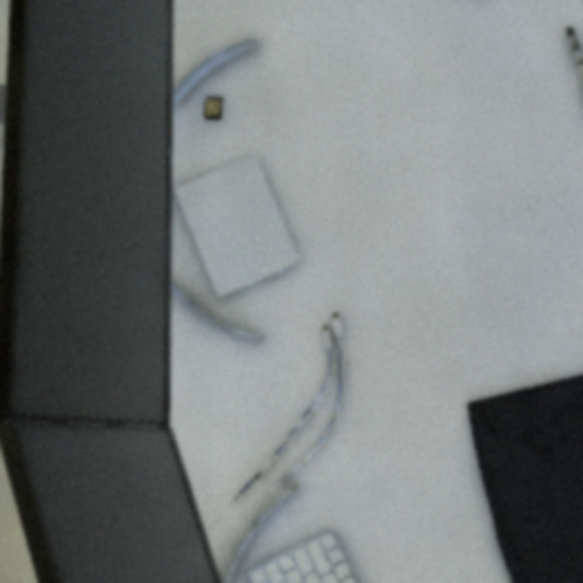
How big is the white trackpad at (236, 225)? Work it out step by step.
Physical size: about 15.8 cm
Edge pixels: (215, 173), (260, 281)
Size in the image = sqrt((260 - 215)^2 + (281 - 173)^2) = 117 px
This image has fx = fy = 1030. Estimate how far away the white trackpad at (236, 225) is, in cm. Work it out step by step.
Distance = focal length * physical size / size in the image = 1030 * 15.8 / 117 = 139.1 cm
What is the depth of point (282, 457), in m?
1.28
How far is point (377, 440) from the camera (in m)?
1.28
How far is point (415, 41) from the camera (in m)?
1.39
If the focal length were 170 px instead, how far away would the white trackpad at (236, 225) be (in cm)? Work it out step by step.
Distance = focal length * physical size / size in the image = 170 * 15.8 / 117 = 23.0 cm
